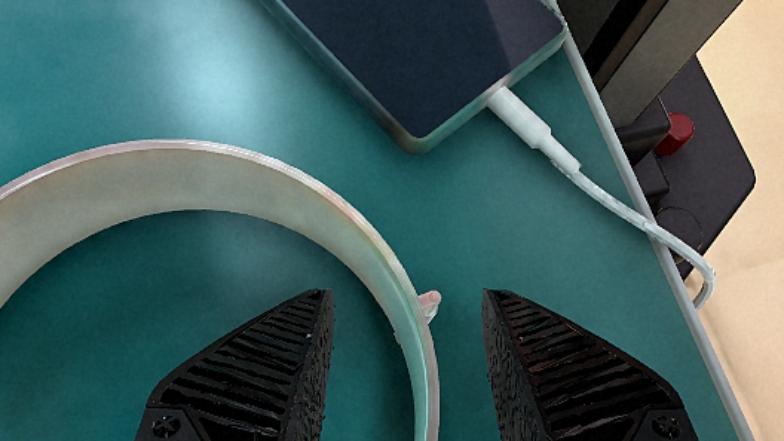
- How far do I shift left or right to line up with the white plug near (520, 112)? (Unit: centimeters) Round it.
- 4 centimeters right to line up with the white plug near (520, 112).
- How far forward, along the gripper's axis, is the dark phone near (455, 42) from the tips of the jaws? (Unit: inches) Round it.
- 4 inches or so.
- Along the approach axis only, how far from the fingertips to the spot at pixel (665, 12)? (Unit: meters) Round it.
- Around 0.35 meters to go.
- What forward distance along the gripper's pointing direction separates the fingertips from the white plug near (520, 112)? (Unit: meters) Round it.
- The white plug near (520, 112): 0.08 meters.
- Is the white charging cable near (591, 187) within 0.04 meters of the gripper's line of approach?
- no
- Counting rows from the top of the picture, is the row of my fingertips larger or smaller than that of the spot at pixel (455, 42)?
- The row number is larger for the fingertips.
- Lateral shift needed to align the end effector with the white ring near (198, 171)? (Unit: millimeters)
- 53 millimeters left or so.
